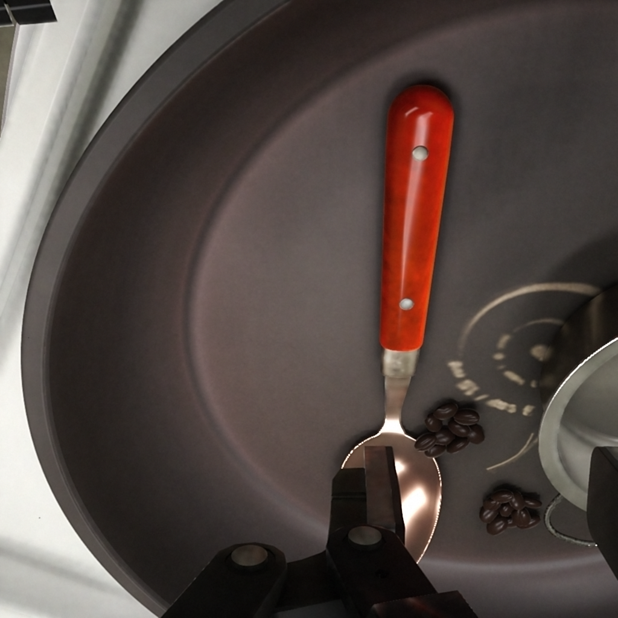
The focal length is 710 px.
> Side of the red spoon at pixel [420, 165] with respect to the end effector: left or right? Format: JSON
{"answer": "left"}
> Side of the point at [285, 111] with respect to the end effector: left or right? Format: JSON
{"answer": "left"}
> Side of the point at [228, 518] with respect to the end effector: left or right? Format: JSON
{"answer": "left"}
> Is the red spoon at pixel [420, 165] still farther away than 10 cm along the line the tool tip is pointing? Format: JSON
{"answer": false}
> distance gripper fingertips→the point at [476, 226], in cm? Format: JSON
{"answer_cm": 8.8}
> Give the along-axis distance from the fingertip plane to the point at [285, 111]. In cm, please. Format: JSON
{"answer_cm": 5.5}
